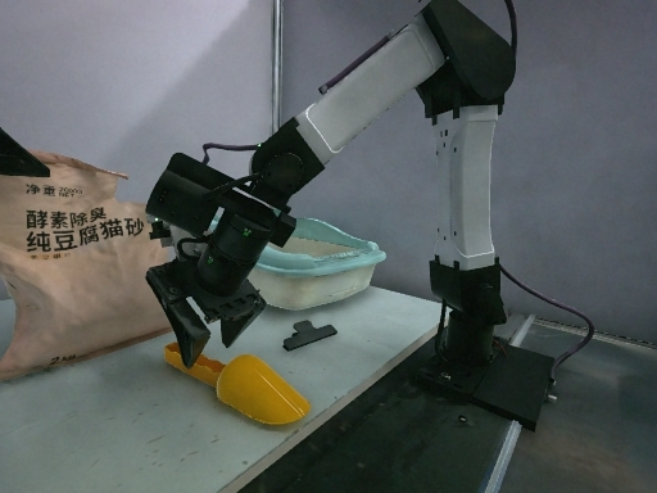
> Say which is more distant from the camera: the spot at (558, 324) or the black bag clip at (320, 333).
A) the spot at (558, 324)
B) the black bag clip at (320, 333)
A
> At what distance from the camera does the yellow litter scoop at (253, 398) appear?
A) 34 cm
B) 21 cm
A
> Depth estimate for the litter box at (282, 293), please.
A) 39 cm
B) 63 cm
B
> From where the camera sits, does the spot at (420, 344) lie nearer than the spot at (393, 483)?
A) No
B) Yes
A
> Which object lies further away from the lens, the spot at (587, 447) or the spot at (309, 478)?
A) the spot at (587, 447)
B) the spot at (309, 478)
A
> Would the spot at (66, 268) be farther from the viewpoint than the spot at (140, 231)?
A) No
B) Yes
A
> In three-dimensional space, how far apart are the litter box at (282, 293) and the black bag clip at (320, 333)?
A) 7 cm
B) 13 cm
B
